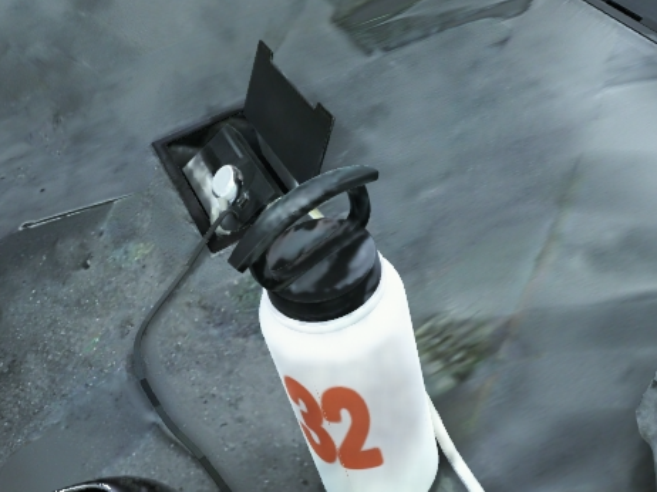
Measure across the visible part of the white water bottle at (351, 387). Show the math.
Physical size ≈ 8.7 cm
Edge pixels: (291, 406), (420, 366)
Apparent size = √((420 − 291)² + (406 − 366)²) = 135 px
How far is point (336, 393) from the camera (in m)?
0.499
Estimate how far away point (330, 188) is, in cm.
45.2
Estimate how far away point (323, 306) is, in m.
0.461
